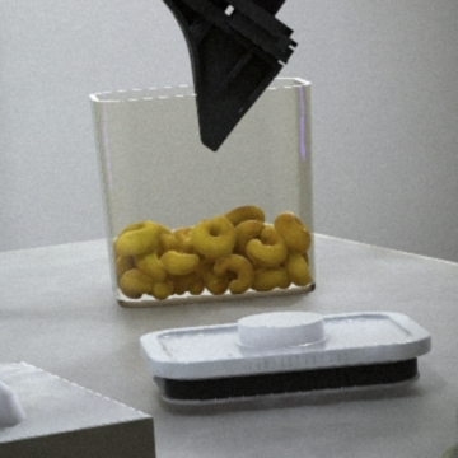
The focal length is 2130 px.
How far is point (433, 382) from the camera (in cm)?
122.2
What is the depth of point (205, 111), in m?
1.510
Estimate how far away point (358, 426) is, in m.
1.129
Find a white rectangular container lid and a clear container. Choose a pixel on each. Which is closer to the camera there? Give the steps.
White rectangular container lid: at (228, 373), depth ≈ 117.7 cm
Clear container: at (158, 167), depth ≈ 152.0 cm
Compare the depths: 117.7 < 152.0
Closer to the camera: white rectangular container lid
